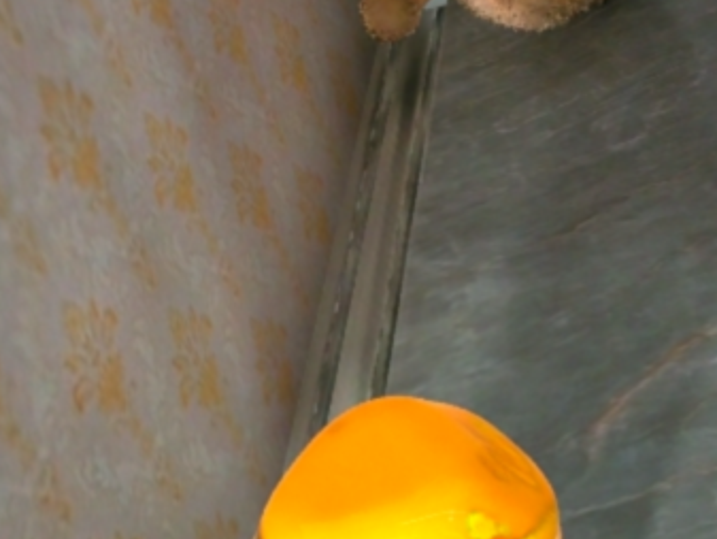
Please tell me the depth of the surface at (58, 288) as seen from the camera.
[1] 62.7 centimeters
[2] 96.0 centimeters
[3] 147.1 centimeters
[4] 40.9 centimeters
1
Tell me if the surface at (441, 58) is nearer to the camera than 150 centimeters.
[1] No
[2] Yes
2
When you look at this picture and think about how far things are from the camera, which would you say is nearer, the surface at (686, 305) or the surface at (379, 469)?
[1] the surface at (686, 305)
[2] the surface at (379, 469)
2
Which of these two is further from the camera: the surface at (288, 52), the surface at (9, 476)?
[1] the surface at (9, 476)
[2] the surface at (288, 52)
2
